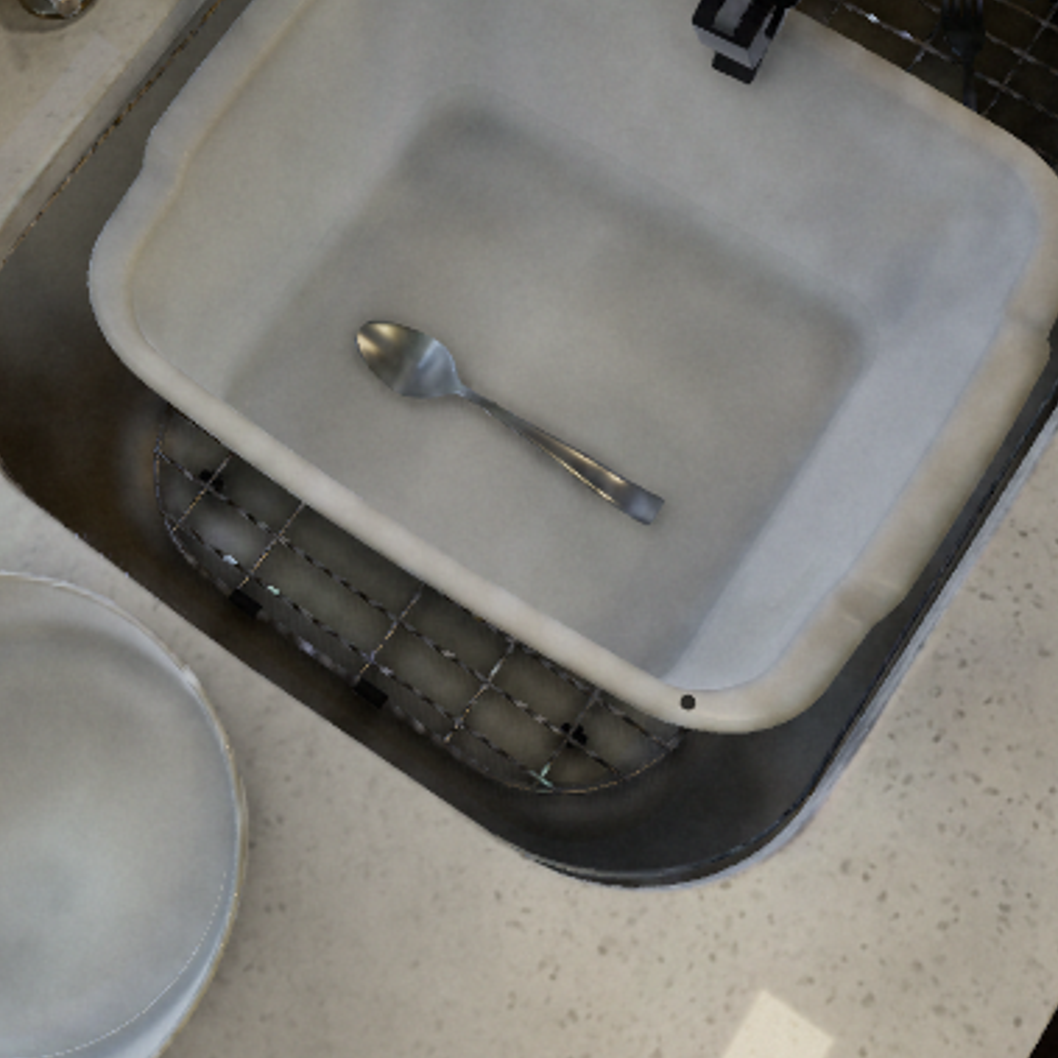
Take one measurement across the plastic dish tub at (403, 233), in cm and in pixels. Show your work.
Actual size ≈ 37.9 cm
Edges: (209, 53), (962, 505)
Size in the image = √((962 − 209)² + (505 − 53)²) = 878 px
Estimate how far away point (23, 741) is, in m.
0.438
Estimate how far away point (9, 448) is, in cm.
54.3
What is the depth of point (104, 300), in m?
0.519
